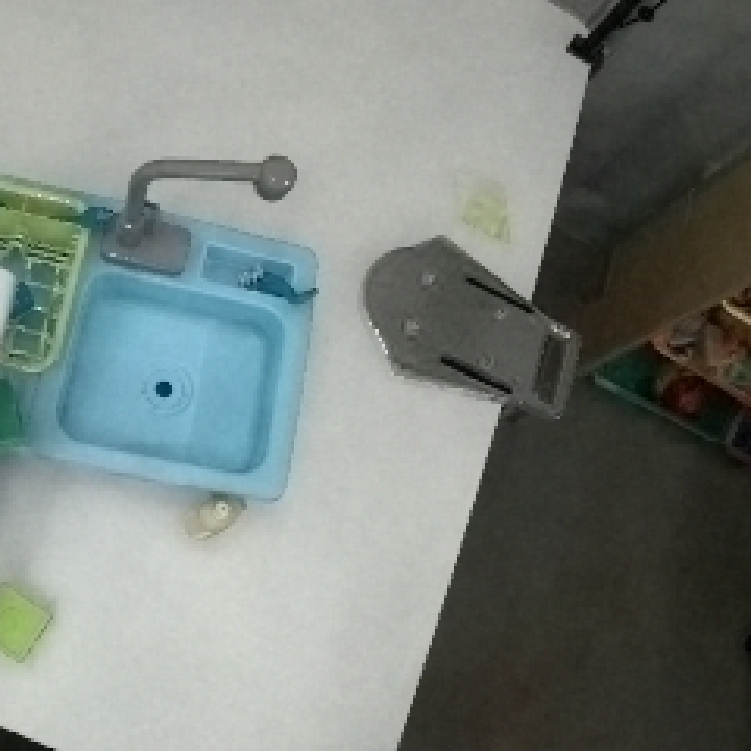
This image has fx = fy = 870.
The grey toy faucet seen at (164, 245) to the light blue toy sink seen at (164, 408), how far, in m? Around 0.16 m.
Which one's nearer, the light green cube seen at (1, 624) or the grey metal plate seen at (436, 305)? The light green cube.
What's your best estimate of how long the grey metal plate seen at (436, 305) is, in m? Around 0.29 m.
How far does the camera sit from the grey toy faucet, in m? Around 0.81 m.
